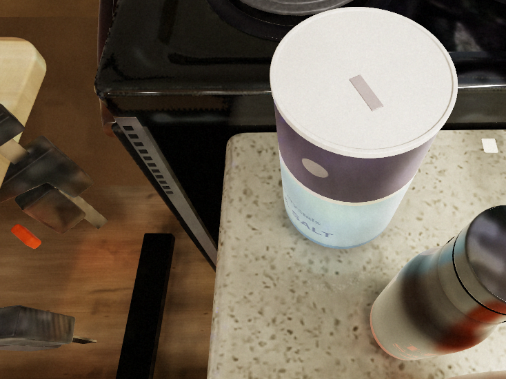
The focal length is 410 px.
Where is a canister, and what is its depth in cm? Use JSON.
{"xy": [347, 107], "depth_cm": 18.0}
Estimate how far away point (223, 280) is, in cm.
28.2
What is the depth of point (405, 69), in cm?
19.1
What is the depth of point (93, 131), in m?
1.349
